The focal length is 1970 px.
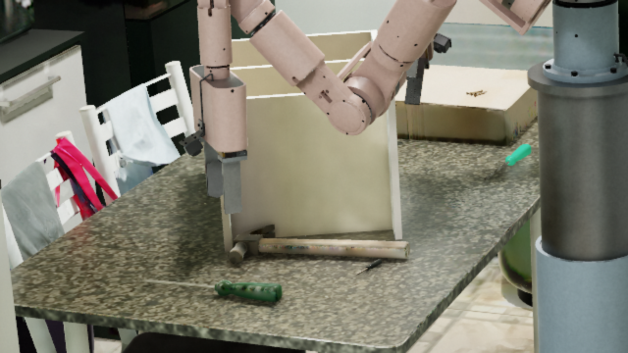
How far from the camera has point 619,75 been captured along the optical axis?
9.899 ft

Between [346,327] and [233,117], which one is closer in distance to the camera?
[233,117]

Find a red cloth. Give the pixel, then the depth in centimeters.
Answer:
[69, 151], 368.6 centimeters

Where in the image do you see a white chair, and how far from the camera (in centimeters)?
[172,98], 413.7 centimeters

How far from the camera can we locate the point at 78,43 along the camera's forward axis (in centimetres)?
471.5

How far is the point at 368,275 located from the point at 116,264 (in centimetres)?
43.7

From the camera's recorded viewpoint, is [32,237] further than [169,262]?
Yes

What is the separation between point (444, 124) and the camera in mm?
3799

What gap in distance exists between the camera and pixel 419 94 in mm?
3385

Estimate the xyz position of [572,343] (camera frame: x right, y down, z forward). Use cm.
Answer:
(41.2, 26.6, 313.2)

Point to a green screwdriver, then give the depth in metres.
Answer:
(526, 150), 3.686 metres

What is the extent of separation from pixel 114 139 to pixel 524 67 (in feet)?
5.20

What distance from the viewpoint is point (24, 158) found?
176.40 inches

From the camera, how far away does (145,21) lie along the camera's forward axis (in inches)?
182.36

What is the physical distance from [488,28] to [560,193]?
216.6 cm

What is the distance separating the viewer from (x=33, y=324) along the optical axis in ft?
11.35

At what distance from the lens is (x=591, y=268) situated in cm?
308.0

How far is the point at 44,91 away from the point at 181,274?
1.41 m

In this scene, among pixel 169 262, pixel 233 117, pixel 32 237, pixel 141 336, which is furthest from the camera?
pixel 141 336

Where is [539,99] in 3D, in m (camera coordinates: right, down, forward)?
(0.351, -0.120, 3.067)
